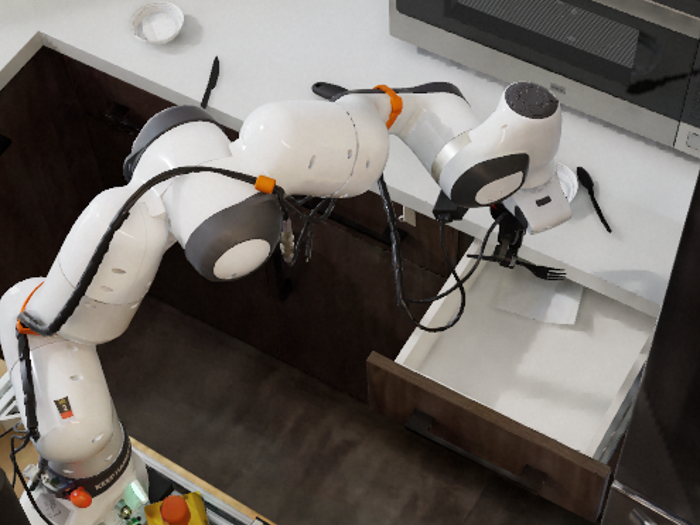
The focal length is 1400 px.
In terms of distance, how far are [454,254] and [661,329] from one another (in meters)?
0.759

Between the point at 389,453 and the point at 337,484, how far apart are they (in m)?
0.128

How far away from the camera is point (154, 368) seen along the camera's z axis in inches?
118.80

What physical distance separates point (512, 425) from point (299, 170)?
24.70 inches

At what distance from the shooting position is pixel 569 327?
2.205 metres

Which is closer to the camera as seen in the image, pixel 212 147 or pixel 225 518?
pixel 212 147

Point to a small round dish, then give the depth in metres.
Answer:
(160, 17), 2.408 metres

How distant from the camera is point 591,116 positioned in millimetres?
2253

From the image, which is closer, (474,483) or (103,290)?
(103,290)

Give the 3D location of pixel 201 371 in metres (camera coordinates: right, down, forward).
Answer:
(-0.320, 0.235, 3.010)

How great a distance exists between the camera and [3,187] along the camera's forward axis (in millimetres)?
2513

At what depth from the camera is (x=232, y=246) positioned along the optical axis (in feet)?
4.920

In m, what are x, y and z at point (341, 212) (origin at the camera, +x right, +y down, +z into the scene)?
(-0.014, -0.083, 2.342)

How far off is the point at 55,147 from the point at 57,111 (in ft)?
0.263

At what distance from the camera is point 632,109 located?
2161 millimetres

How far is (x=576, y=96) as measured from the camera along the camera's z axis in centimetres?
220.7

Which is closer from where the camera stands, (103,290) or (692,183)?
(103,290)

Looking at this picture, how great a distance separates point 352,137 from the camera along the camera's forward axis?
1.580 m
